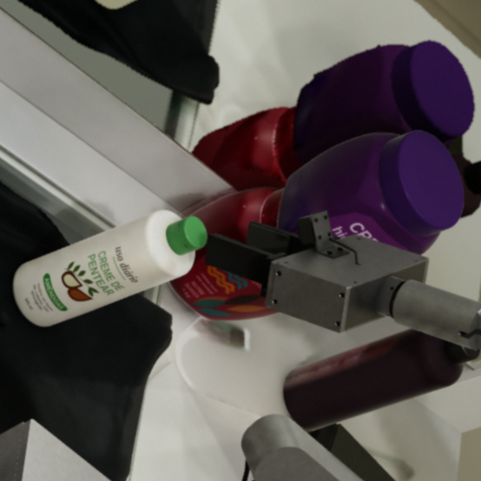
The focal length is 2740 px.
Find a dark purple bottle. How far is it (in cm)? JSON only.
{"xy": [342, 383], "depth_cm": 288.9}
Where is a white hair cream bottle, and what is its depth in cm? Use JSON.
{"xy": [106, 268], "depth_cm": 259.1}
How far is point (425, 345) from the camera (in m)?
2.83
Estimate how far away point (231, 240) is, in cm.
253.1
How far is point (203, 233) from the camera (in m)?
2.57
